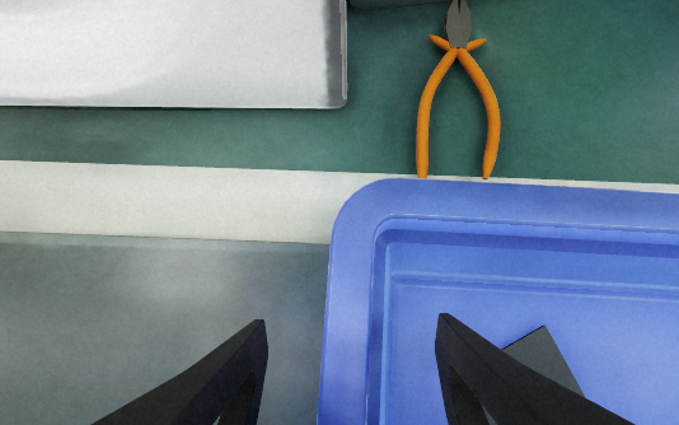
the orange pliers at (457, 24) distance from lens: 7.4 in.
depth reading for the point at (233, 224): 6.6 in.
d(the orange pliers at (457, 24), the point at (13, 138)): 9.5 in.
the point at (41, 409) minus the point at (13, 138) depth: -1.5 in.
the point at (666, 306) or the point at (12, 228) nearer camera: The point at (666, 306).
